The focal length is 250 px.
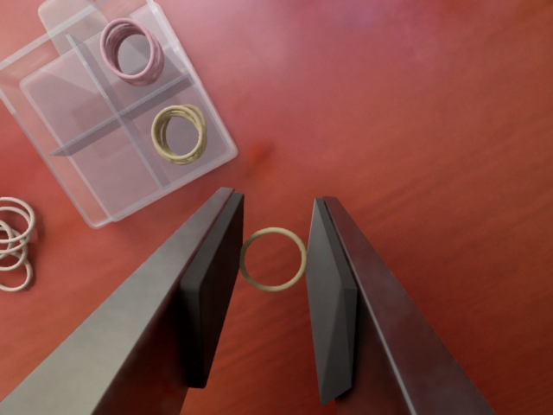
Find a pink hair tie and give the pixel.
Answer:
(140, 76)

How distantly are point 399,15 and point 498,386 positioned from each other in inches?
7.32

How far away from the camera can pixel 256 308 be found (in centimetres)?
12.3

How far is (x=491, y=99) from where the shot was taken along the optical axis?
0.347ft

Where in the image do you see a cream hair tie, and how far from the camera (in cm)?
(292, 281), 7.6 cm

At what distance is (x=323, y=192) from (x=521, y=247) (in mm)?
97

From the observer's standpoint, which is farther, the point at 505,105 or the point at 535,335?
the point at 535,335

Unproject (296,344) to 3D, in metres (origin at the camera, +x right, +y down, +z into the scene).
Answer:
(0.010, 0.069, 0.127)

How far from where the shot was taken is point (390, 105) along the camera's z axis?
0.106 meters

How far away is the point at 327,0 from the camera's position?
0.099 meters

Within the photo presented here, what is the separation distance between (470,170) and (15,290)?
216mm

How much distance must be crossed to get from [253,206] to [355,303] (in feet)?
0.269

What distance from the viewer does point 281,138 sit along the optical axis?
108 mm

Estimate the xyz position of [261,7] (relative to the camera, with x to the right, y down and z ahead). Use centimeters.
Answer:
(-0.6, -7.9, 9.9)

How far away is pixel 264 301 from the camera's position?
0.122 meters

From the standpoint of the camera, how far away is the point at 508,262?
0.119 m

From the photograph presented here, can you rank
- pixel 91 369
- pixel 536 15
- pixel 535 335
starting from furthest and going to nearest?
pixel 535 335 > pixel 536 15 > pixel 91 369

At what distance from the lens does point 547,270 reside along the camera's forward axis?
12.0 centimetres

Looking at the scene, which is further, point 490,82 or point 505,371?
point 505,371
